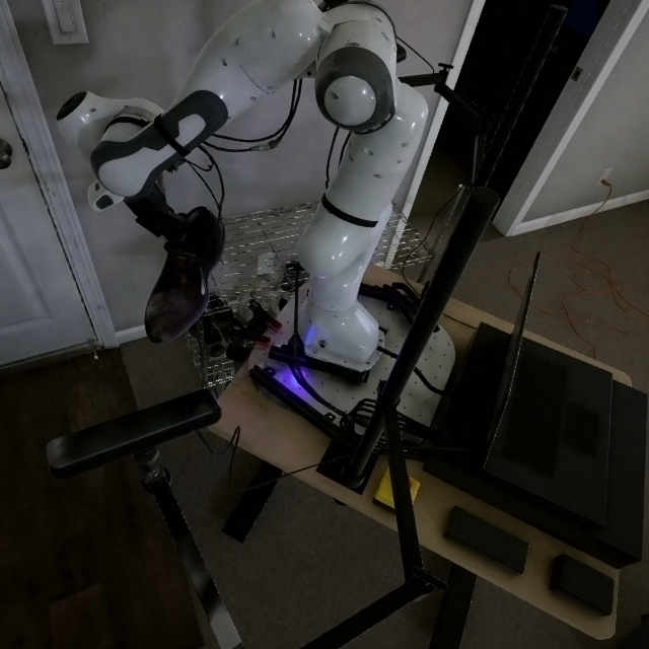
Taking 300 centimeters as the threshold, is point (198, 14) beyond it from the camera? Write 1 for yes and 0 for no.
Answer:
0
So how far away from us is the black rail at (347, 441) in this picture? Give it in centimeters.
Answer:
Estimated at 104.4 centimeters.
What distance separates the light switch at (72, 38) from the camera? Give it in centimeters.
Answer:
Somewhere near 114.7 centimeters.
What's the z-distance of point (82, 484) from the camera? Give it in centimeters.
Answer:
Close to 167.3 centimeters.
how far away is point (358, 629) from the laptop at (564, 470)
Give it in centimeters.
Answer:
Around 65.6 centimeters, point to point.
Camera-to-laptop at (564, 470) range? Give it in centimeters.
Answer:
About 99.4 centimeters from the camera.
